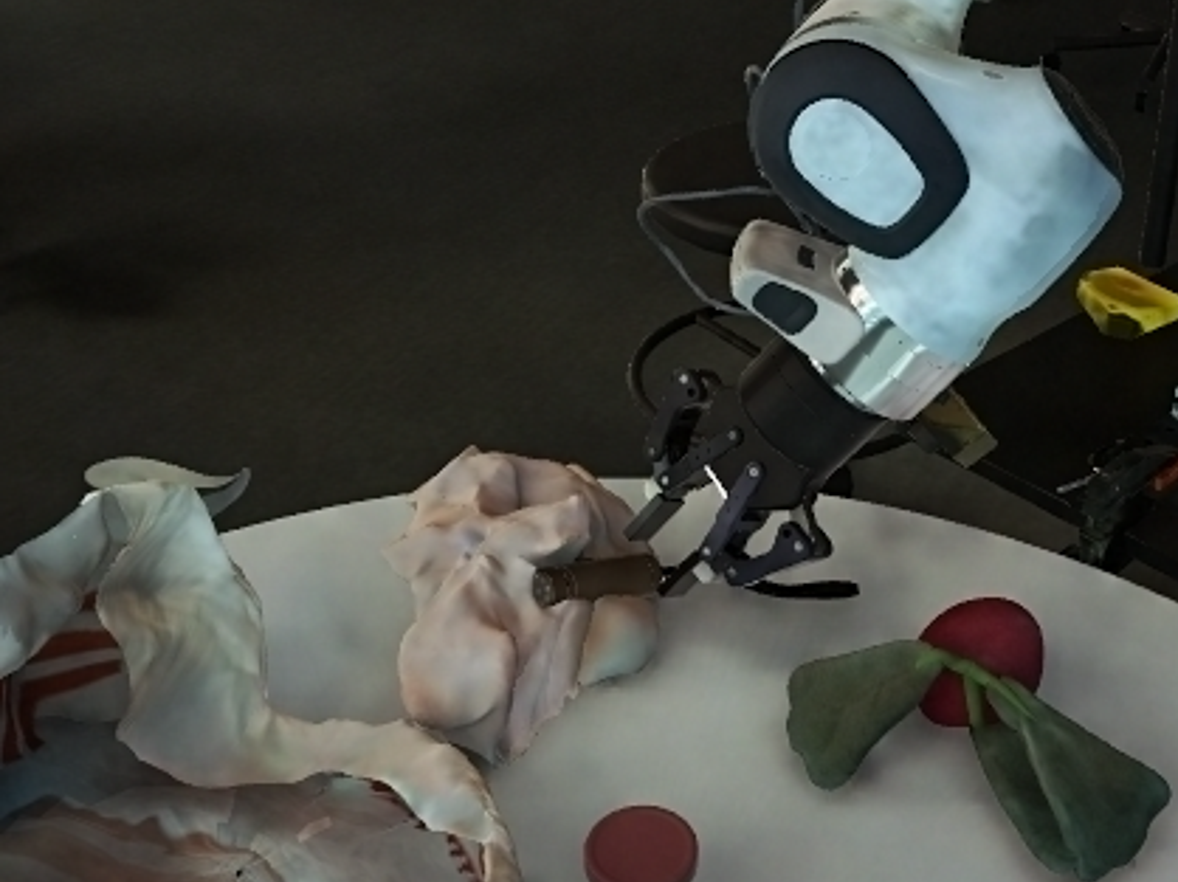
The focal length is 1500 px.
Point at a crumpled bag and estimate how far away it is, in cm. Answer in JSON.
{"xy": [452, 683], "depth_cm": 76.2}
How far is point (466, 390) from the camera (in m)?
2.590
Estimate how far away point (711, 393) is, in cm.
85.5
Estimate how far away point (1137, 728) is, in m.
0.802
